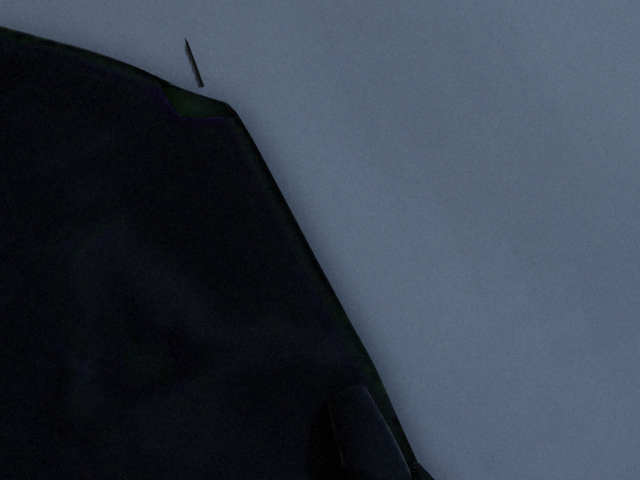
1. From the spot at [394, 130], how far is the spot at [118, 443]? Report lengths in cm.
9.5 cm.
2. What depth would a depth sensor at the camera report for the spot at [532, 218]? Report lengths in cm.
13.7 cm.
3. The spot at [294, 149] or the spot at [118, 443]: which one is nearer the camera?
The spot at [118, 443].
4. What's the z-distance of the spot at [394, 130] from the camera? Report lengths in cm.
14.7 cm.
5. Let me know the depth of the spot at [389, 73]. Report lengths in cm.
15.0 cm.
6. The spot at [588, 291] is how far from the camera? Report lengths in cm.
13.4 cm.
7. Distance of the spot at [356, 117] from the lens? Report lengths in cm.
15.0 cm.
